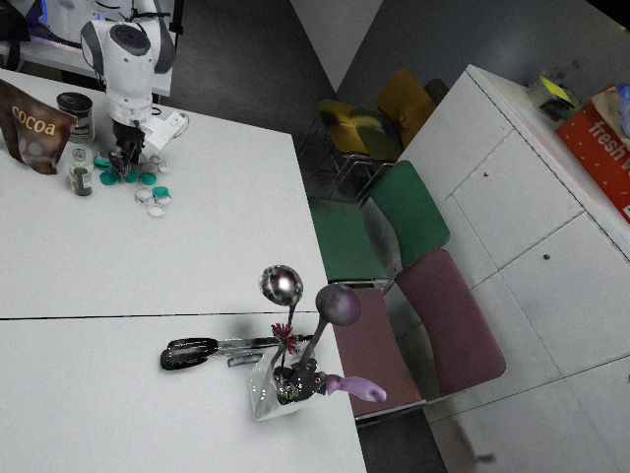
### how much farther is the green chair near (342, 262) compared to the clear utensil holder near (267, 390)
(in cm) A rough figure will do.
About 82 cm.

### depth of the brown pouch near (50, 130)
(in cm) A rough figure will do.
It's about 74 cm away.

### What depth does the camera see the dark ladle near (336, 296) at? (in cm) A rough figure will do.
The camera is 63 cm from the dark ladle near (336, 296).

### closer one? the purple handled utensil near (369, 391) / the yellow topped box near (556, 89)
The nearer one is the purple handled utensil.

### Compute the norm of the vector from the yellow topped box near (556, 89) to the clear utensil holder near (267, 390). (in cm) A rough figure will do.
Roughly 166 cm.

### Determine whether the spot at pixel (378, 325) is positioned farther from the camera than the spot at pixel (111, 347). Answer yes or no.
Yes.

